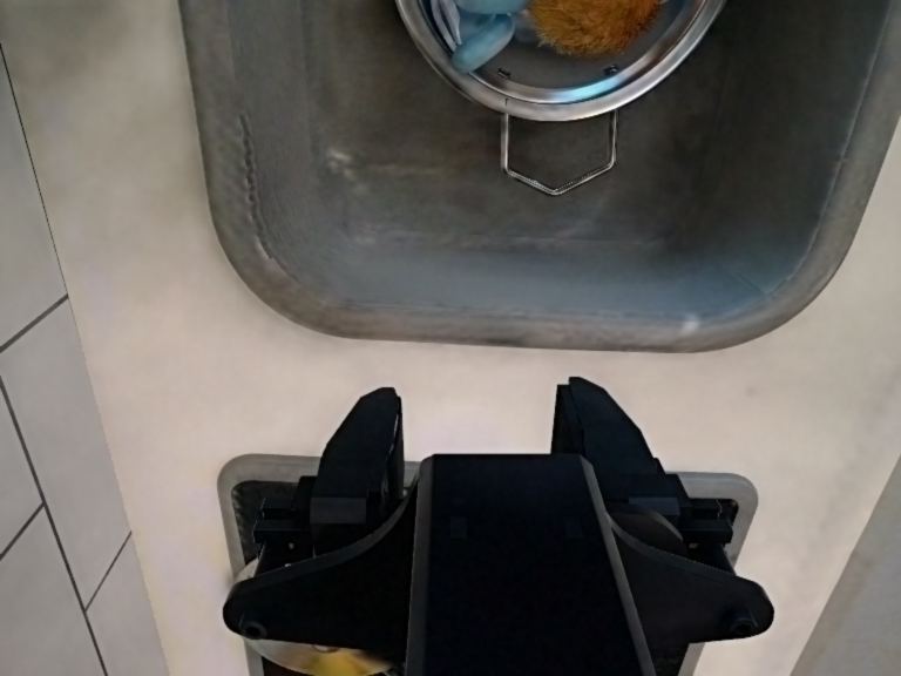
Prompt: Estimate the distance from the fingertips to the plush toy.
Response: The plush toy sits 4 inches from the gripper's fingertips.

Prompt: Determine the left-right offset of pixel x=677, y=201 from the fingertips.
Response: The sideways correction needed to align the end effector with pixel x=677, y=201 is 3 inches right.

Prompt: can u tell if pixel x=75, y=215 is left or right of gripper
Response: The side of the gripper that pixel x=75, y=215 is on is the left.

Prompt: From the tips of the fingers, how far forward along the approach axis is pixel x=141, y=204?
Response: Depth-wise, along the approach, pixel x=141, y=204 lies in front of the fingers by 1 inch.

Prompt: Does the end effector need a leftward or rightward shift to align with pixel x=141, y=204?
Response: To center on pixel x=141, y=204, the arm must translate left.

